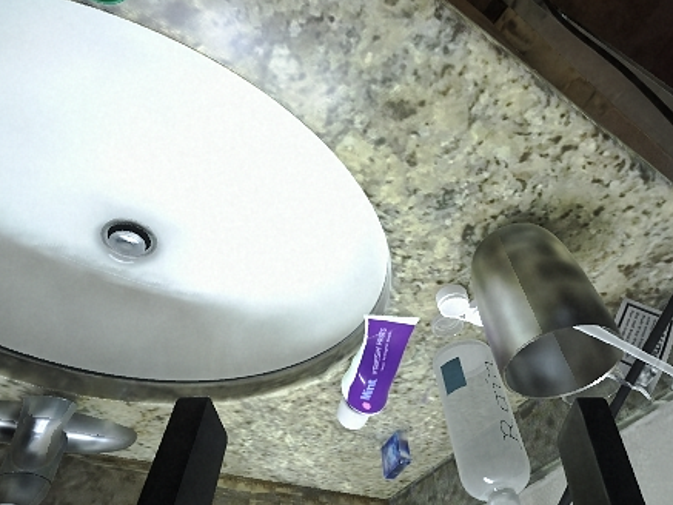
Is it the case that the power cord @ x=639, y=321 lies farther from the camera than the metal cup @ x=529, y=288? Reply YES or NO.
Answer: YES.
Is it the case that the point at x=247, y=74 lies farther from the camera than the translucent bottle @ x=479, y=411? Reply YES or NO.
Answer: NO.
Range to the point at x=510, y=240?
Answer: 33.3 cm.
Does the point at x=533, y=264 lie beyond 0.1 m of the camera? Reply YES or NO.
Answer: YES.
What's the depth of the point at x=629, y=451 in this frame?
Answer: 41.7 cm.
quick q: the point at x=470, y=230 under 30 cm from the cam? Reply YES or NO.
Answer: NO.
